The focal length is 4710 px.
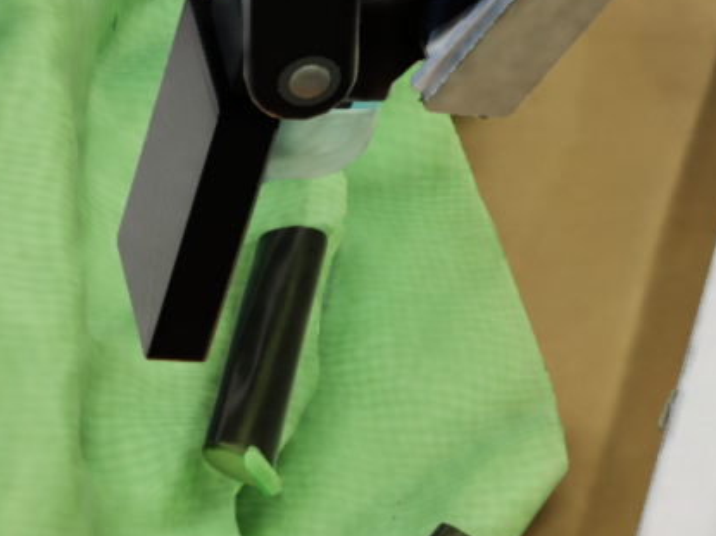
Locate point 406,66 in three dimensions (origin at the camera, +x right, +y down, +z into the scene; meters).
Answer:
(0.005, -0.022, 0.510)

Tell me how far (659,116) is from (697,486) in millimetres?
172

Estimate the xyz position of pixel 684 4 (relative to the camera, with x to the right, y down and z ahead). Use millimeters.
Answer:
(58, -47, 839)

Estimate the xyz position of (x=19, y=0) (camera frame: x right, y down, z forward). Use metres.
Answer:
(-0.054, -0.043, 0.756)

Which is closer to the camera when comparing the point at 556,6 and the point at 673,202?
the point at 556,6

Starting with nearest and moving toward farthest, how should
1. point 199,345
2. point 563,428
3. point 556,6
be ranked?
1. point 556,6
2. point 199,345
3. point 563,428

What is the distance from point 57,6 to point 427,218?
0.080 m

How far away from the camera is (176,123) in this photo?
1.712 ft

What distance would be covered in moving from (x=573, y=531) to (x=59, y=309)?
3.57 inches

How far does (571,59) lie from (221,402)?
0.128 metres

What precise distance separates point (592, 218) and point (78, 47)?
0.094 m

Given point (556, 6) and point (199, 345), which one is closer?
point (556, 6)

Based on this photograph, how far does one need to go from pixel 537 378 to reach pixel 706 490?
0.116 m

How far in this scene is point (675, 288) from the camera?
78.1cm

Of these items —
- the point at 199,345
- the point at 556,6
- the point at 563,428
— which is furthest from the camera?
the point at 563,428

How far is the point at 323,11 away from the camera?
49.5cm

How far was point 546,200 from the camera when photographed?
31.53 inches

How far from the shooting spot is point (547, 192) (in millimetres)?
802

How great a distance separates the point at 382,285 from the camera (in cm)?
78.4

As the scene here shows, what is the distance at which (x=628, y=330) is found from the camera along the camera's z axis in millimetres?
774

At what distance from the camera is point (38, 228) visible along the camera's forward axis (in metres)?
0.726

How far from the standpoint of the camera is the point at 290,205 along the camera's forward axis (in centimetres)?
76.2
